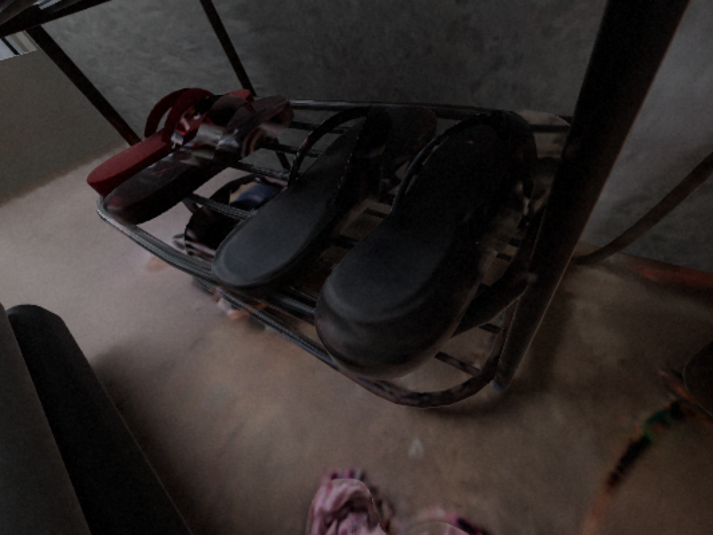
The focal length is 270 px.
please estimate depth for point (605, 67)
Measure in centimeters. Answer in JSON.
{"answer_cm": 7.6}
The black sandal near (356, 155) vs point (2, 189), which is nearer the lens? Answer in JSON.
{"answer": "black sandal near (356, 155)"}
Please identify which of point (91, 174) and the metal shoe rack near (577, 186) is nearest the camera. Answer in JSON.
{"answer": "metal shoe rack near (577, 186)"}
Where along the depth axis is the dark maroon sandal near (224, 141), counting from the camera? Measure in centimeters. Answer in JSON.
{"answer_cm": 34.2}
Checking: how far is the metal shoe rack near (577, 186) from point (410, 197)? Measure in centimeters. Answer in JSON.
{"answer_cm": 10.9}
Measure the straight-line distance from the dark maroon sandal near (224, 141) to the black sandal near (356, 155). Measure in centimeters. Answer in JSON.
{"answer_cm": 22.2}
